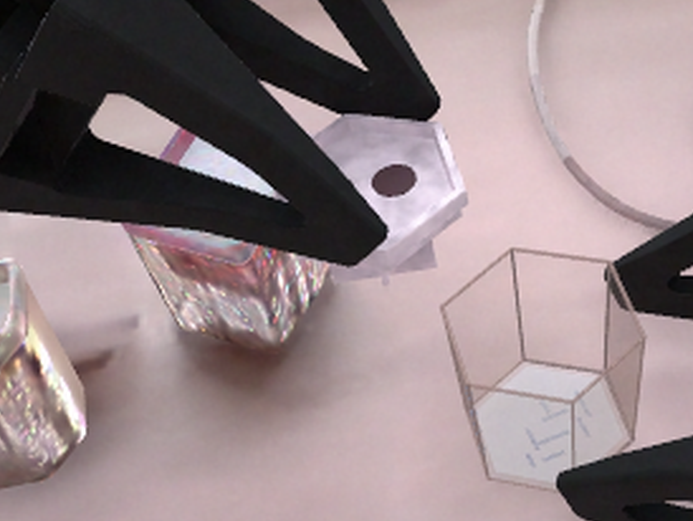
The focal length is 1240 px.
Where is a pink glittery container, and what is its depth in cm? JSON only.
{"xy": [223, 289], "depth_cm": 32.3}
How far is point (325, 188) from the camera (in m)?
0.232
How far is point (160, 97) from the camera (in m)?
0.210
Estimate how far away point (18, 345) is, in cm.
29.7
